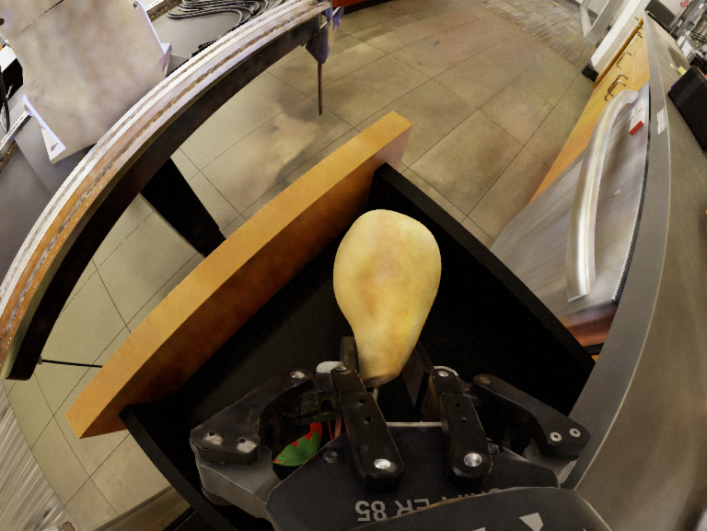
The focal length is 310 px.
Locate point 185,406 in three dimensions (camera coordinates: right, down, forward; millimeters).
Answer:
(-129, 107, 194)

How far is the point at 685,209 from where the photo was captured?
14.9cm

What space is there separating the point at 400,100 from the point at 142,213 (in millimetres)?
1254

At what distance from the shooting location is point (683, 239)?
0.138 meters

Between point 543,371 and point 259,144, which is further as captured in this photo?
point 259,144

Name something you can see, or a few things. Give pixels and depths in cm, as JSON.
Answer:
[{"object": "yellow pear", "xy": [386, 307], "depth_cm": 14.8}]

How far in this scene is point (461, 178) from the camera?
1175 millimetres

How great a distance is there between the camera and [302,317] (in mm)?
225

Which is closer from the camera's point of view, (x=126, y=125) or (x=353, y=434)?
(x=353, y=434)

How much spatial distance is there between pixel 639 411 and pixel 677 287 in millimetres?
95

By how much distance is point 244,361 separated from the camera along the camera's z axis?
0.210 meters

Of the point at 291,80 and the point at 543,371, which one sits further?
the point at 291,80

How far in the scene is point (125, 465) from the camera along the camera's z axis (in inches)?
28.17

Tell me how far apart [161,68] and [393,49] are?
5.509ft

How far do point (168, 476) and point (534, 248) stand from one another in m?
0.548

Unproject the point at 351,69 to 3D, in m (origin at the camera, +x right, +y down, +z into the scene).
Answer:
(-0.012, -1.008, 1.365)

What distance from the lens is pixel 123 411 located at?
13.9 centimetres

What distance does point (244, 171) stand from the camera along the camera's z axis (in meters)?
1.113
